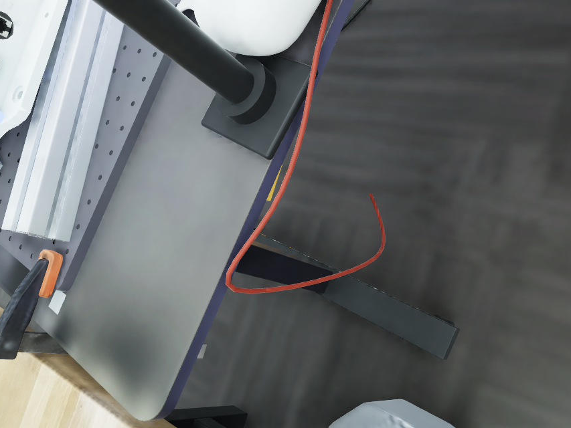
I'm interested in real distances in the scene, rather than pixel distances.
From the spot at (265,2), how far is the spot at (169,317)? Reply in plain English.
Straight-line distance, the spot at (265,2) to the spot at (169,317): 9.7 inches.
How far do you reckon the spot at (21,138) is from the spot at (298,77)? Use a full sentence.
The 3D distance between the spot at (21,138) and the spot at (298,77) comes to 14.4 inches.
how far away is the spot at (3,154) from the camera in this shot
Use a full sentence.
The spot at (3,154) appears at a camera distance of 23.3 inches.
Say the depth of the spot at (198,329). Use a full sentence.
Relative to the camera, the spot at (198,329) sits at a depth of 15.3 inches.
the depth at the spot at (169,317)? Use a full sentence.
Measured from the camera, the spot at (169,317) is 16.0 inches away.
Give me the range from the camera to the spot at (21,138). Use a full sentence.
In this image, the depth of the spot at (21,138) is roughly 22.8 inches.
Work out how far the spot at (298,77) is from the camera's viewpoint. Use a full sentence.
Judging by eye, the spot at (298,77) is 15.0 inches from the camera.
